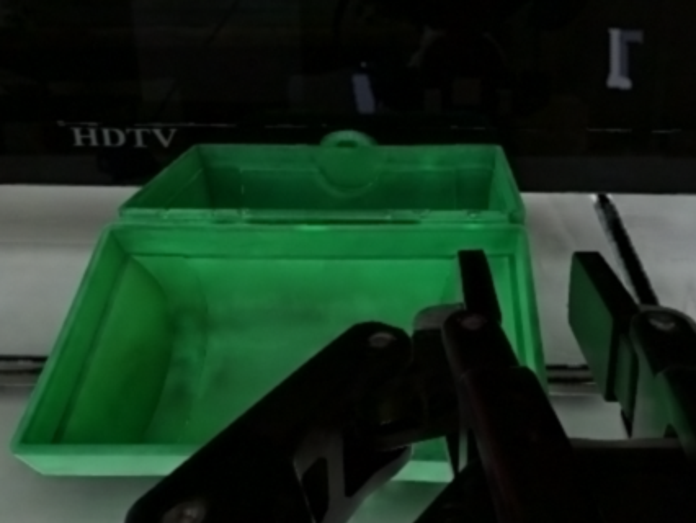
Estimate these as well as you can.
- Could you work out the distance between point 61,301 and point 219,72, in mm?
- 122mm
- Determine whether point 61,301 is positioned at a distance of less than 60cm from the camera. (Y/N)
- Y
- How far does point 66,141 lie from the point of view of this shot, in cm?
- 29.7cm
